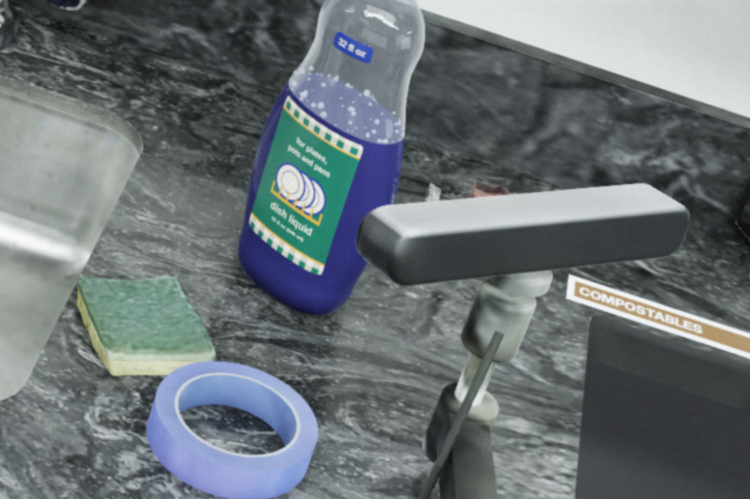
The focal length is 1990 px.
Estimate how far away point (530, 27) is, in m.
1.601
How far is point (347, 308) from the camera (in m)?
1.421
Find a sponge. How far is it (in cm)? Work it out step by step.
Location: (129, 312)
Opposite edges: (85, 326), (203, 326)
Span in pixels = 203 - 85 = 118 px
Real span ≈ 7.8 cm
Depth = focal length * real span / span in pixels = 1990 * 7.8 / 118 = 131.5 cm
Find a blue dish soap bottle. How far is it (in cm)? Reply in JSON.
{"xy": [348, 76], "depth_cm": 129.4}
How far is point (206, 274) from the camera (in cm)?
140.6
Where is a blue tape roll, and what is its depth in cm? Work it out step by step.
Location: (296, 427)
Opposite edges: (153, 404), (310, 457)
Span in pixels = sqrt((310 - 153)^2 + (457 - 404)^2) = 166 px
Real span ≈ 10.3 cm
Depth = focal length * real span / span in pixels = 1990 * 10.3 / 166 = 123.5 cm
